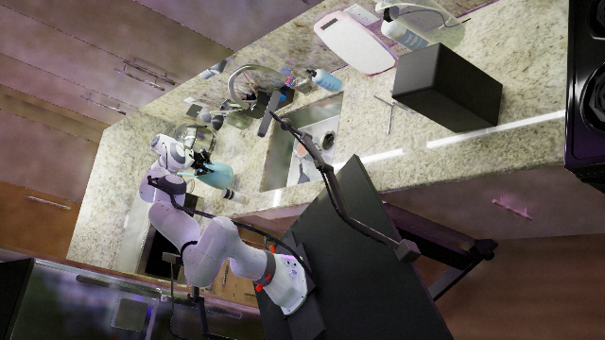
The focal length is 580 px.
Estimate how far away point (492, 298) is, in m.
2.532
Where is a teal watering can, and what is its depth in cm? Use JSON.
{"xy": [223, 173], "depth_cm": 281.3}
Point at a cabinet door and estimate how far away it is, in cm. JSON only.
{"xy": [199, 53], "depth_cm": 196.6}
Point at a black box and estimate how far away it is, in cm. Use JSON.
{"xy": [440, 93], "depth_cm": 157.3}
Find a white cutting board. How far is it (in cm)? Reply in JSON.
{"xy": [348, 33], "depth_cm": 214.1}
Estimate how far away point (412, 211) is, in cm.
230.0
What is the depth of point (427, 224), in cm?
245.5
